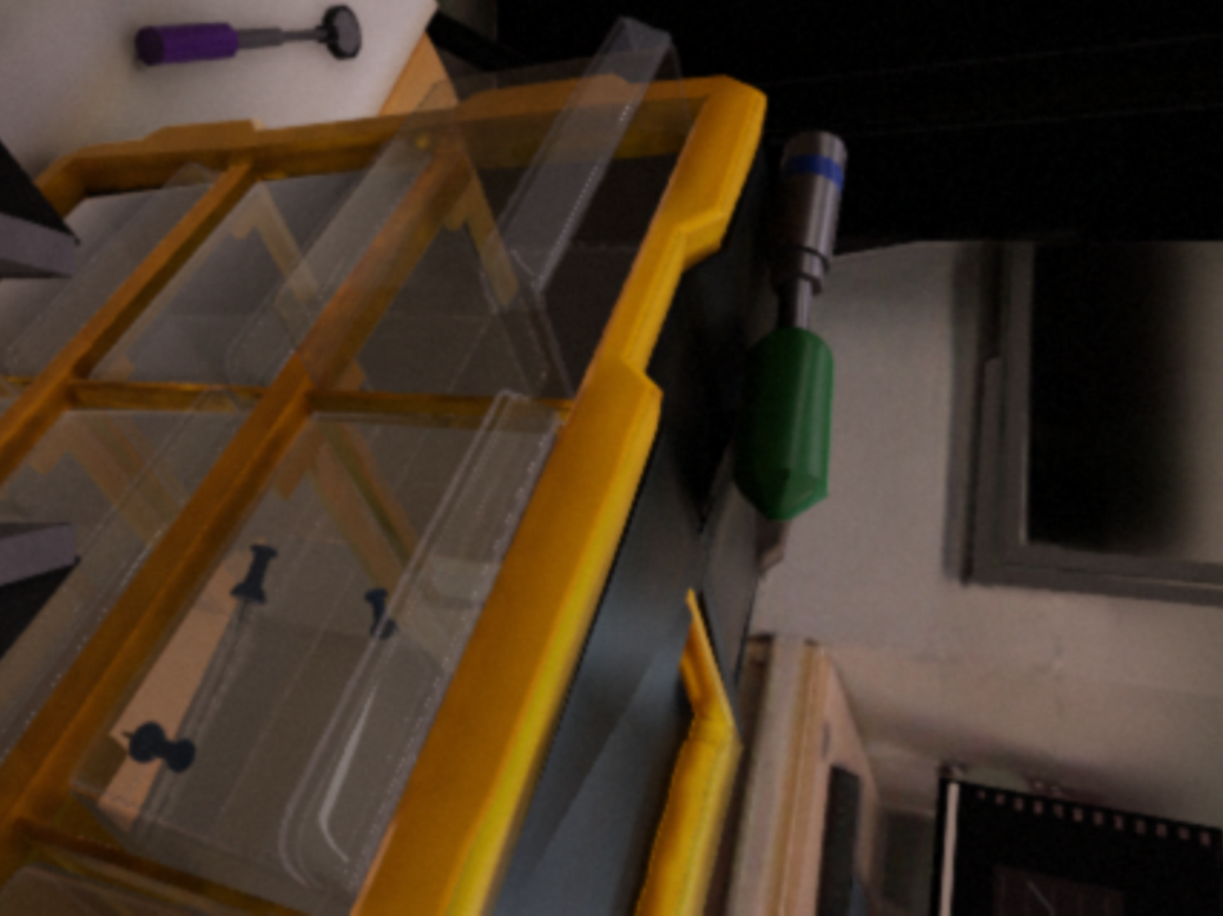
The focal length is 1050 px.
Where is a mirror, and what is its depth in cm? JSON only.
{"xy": [343, 47], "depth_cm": 63.9}
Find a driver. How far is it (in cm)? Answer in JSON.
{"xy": [796, 357], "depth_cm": 28.9}
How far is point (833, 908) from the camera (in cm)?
135.4
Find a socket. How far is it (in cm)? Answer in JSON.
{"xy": [799, 188], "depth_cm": 32.4}
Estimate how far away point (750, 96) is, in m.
0.315
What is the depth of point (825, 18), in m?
1.791
